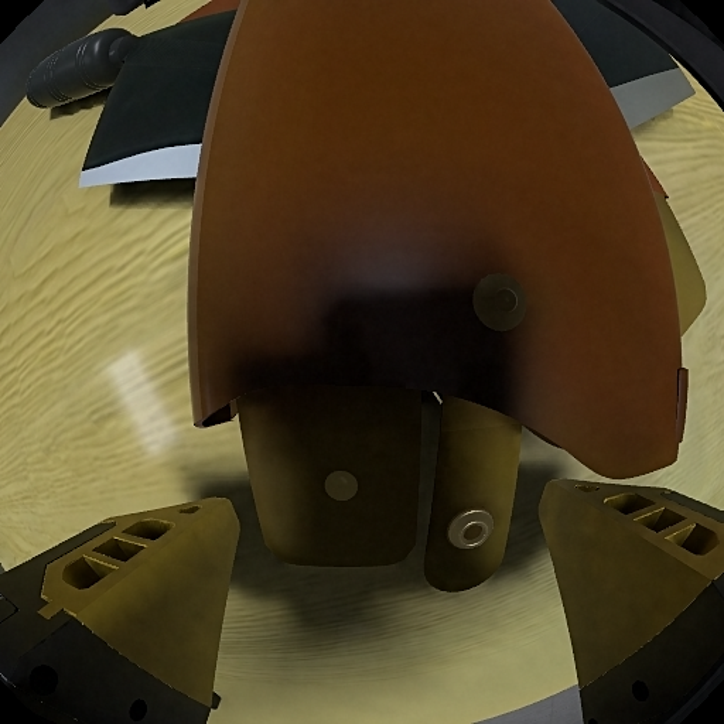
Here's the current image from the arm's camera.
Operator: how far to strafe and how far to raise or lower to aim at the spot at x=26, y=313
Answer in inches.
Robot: 8 left, 2 up
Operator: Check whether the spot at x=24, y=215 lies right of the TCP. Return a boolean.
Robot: False
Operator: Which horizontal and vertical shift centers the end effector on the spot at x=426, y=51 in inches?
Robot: 0 right, 5 up
